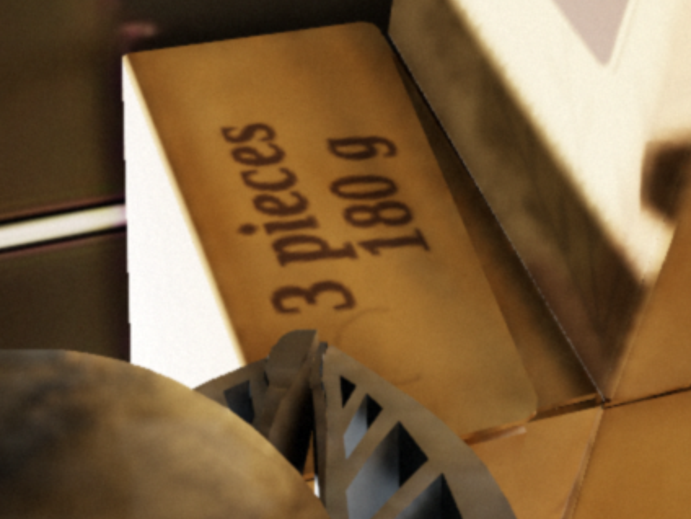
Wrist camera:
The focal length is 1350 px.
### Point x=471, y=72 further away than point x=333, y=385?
yes

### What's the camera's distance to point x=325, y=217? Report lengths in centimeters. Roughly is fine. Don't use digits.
twenty-two centimetres

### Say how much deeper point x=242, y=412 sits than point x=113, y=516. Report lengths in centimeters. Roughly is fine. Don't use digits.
fourteen centimetres

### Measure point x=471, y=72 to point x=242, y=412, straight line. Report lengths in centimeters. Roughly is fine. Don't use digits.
eight centimetres

